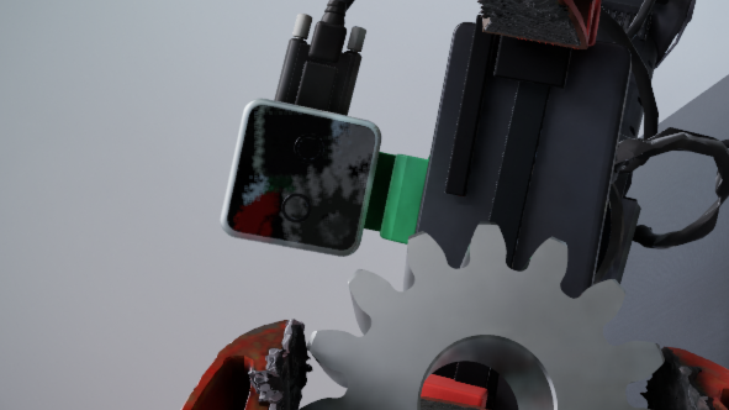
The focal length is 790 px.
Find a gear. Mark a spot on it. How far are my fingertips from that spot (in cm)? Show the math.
Where the fingertips would meet: at (478, 382), depth ≈ 10.1 cm
Gear: at (431, 314), depth ≈ 9.0 cm
Forward = object depth − fingertip depth = 9.0 − 10.1 = -1.1 cm
Right of the fingertips ≈ -0.6 cm
Down from the fingertips ≈ -1.1 cm
Straight-line distance = √(forward² + right² + down²) = √((-1.1)² + (-0.6)² + (-1.1)²) = 1.7 cm
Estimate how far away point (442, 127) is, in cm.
22.7
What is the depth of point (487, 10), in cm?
18.0
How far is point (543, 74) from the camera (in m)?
0.217
